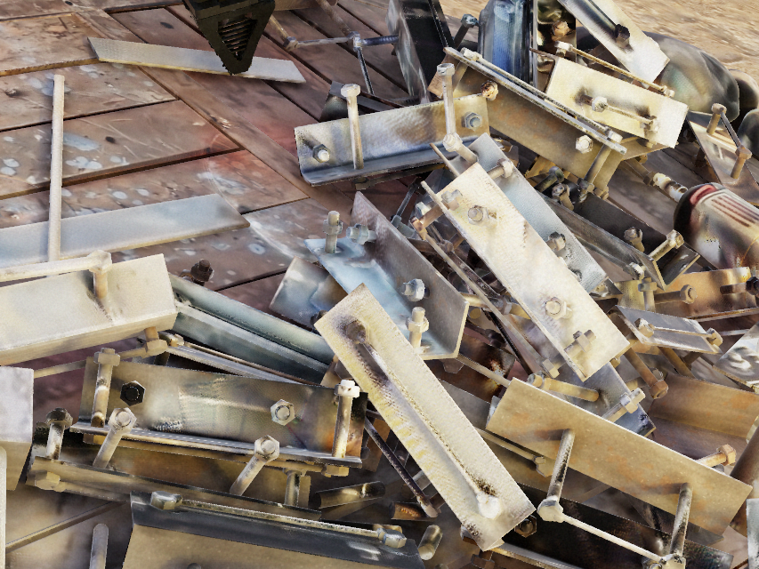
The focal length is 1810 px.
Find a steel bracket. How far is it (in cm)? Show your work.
Position in the image: (245, 402)
Endpoints: (81, 394), (362, 432)
Size in pixels = sqrt((362 - 81)^2 + (432 - 394)^2) = 284 px
Real size: about 16.6 cm
Distance = focal length * real size / size in pixels = 1810 * 16.6 / 284 = 105.8 cm
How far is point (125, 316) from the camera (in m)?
1.059
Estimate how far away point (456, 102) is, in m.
1.457
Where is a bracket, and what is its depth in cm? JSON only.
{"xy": [569, 146], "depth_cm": 150.1}
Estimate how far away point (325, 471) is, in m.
1.047
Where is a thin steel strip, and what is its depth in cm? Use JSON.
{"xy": [199, 61], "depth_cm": 154.1}
